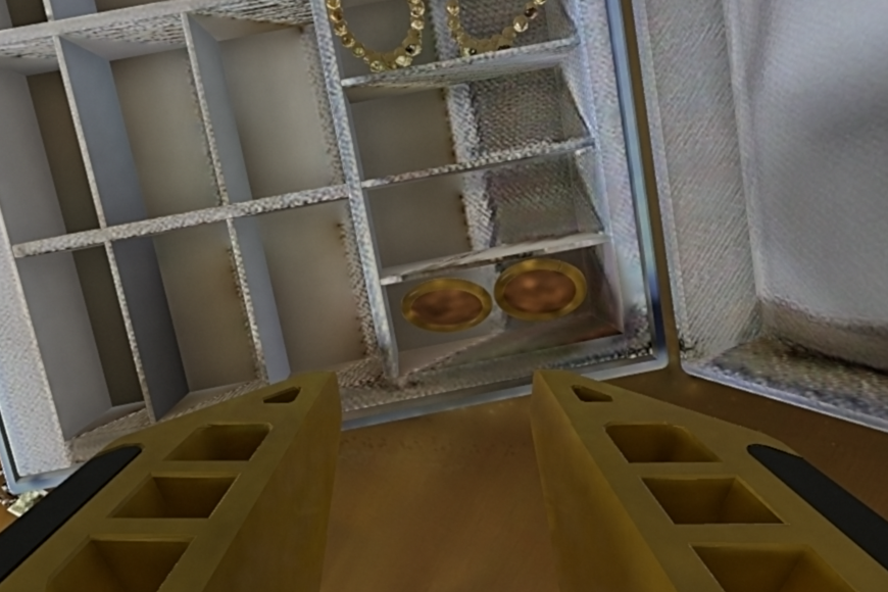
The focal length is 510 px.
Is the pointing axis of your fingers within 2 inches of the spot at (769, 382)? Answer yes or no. No.
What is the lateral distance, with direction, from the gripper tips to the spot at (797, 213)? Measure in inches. That's 3.2 inches right.
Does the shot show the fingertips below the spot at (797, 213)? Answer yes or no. Yes.
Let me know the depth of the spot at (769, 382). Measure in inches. 4.2 inches or so.
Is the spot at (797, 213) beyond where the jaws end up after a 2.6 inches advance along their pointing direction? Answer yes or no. No.
